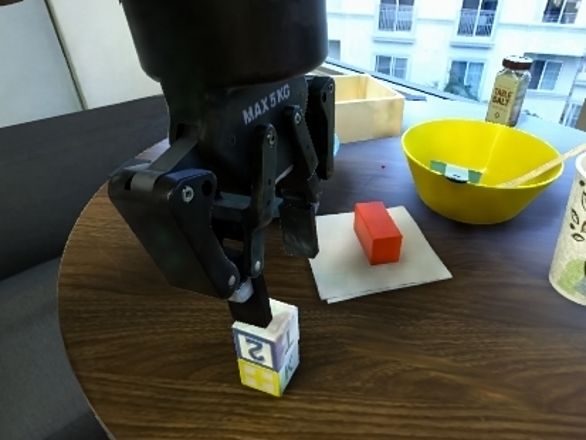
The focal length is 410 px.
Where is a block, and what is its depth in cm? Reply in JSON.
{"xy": [268, 383], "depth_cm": 26.5}
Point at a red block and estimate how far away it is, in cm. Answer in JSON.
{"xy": [375, 237], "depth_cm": 36.2}
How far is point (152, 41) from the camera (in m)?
0.14
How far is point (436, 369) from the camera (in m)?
0.30
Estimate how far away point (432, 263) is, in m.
0.39
